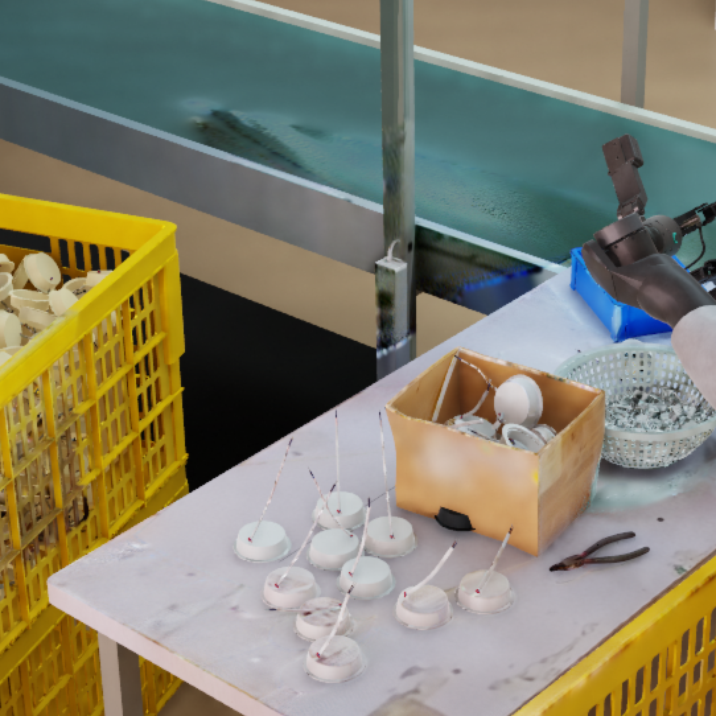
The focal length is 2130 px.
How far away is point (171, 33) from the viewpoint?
14.988 ft

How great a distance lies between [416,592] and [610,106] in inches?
69.20

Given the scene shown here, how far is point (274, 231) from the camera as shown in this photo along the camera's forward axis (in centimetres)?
390.5

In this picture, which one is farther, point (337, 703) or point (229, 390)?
point (229, 390)

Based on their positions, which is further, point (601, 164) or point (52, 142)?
point (52, 142)

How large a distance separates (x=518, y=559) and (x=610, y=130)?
1553 mm

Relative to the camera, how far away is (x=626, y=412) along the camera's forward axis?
9.660 feet

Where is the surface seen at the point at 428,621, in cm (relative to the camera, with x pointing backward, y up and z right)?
(-255.5, -31.6, 8.5)

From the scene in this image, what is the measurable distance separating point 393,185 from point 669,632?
1318mm

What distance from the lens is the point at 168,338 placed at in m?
3.468

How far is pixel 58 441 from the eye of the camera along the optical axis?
10.528 ft

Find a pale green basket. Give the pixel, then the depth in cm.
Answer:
[614,432], 276.7 cm

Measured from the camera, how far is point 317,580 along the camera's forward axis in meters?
2.647

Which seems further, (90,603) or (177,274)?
(177,274)

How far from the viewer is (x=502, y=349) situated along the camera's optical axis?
10.350 feet

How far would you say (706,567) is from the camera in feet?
8.356

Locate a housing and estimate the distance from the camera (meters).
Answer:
[345,546], 2.676 meters

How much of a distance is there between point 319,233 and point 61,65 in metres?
0.884

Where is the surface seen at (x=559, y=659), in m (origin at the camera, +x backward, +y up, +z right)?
(-2.500, -0.355, 0.237)
